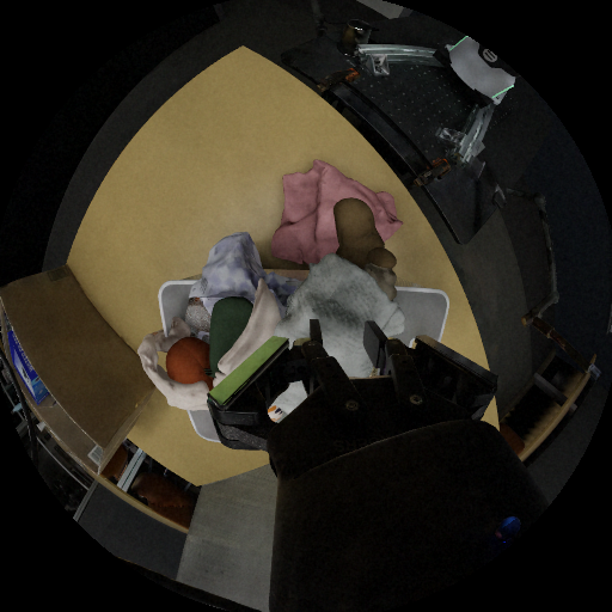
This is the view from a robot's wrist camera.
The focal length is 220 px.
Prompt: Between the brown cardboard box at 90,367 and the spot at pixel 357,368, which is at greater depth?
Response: brown cardboard box at 90,367

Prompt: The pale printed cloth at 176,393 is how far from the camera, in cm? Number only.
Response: 20.0

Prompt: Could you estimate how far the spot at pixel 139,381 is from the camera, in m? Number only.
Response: 0.389

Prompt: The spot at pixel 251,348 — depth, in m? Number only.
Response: 0.198

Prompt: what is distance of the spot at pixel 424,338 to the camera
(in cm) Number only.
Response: 11.8

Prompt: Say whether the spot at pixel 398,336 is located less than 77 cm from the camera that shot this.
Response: yes

